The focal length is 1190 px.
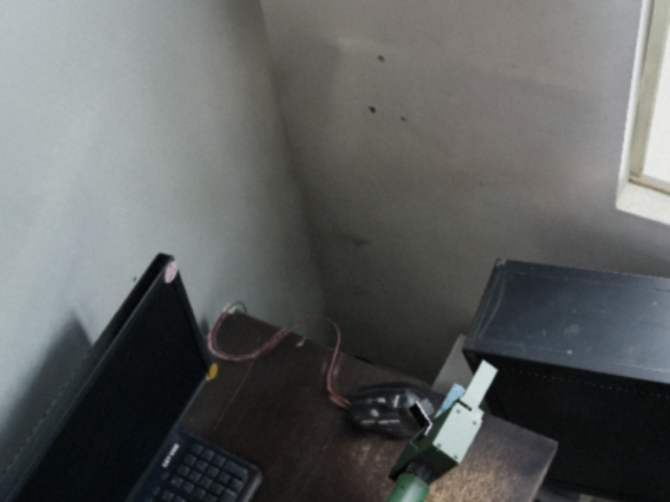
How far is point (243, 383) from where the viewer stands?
1864 millimetres

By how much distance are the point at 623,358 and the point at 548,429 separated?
248 mm

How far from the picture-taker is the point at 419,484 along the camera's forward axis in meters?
1.515

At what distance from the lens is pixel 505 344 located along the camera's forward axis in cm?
172.3

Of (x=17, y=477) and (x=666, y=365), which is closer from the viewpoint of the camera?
(x=17, y=477)

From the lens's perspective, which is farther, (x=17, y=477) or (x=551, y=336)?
(x=551, y=336)

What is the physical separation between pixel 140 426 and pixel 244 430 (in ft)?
0.754

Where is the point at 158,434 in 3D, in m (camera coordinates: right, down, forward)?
(-0.251, 0.262, 1.693)

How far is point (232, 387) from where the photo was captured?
1862 mm

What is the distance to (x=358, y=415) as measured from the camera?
178.9 cm

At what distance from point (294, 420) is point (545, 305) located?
41.9 centimetres

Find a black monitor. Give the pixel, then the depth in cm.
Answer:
[131, 405], 158.2 cm

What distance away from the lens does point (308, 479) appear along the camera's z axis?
69.40 inches

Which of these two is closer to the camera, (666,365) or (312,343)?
(666,365)

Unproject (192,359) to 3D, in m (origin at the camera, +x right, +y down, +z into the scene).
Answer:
(-0.205, 0.157, 1.709)

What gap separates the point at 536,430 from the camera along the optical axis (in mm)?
1866

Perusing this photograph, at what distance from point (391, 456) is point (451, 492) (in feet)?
0.343

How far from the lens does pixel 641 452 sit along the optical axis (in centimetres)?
178.8
